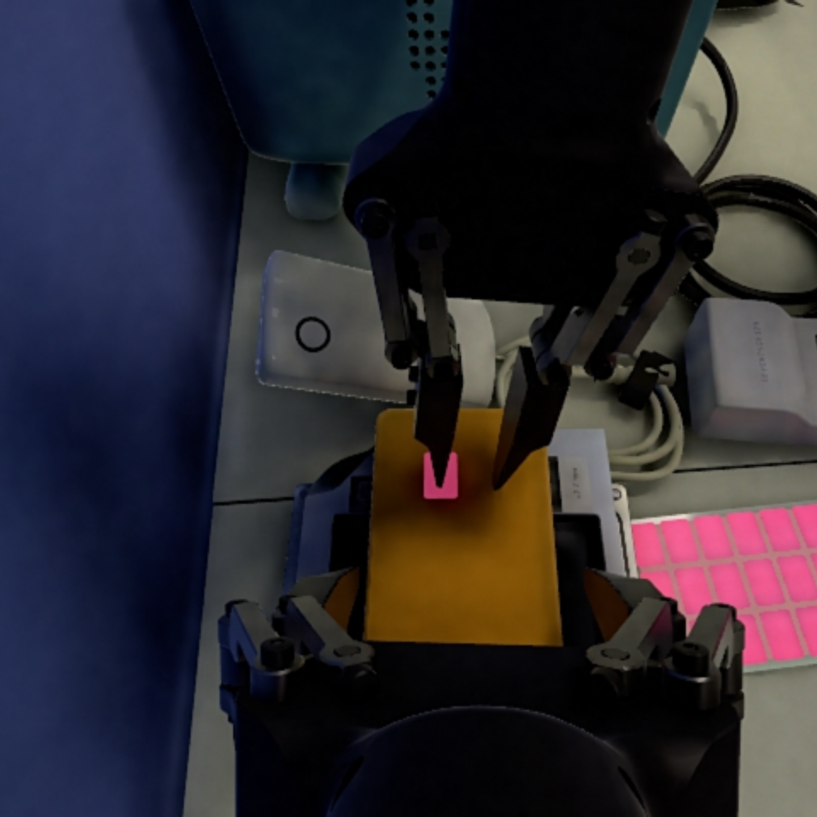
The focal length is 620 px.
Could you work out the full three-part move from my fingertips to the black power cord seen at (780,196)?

Move the gripper 0.182 m to the right, 0.179 m up and 0.145 m forward.

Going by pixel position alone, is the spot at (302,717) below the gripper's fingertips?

Yes.

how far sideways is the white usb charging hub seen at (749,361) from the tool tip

It's 0.126 m to the right.

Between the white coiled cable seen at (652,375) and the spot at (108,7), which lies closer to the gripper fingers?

Closer one's the white coiled cable seen at (652,375).

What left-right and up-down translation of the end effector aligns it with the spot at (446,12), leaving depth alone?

Shift 0.010 m to the left and 0.233 m up.

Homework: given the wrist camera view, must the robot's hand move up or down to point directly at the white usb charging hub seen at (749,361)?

That's a move up.

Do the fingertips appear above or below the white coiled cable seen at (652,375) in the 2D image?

In the 2D image, the fingertips are below the white coiled cable seen at (652,375).

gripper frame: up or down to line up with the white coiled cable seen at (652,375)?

In the gripper's frame, pointing straight at the white coiled cable seen at (652,375) requires the gripper to move up.

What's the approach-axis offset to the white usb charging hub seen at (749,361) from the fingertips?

Close to 0.057 m.

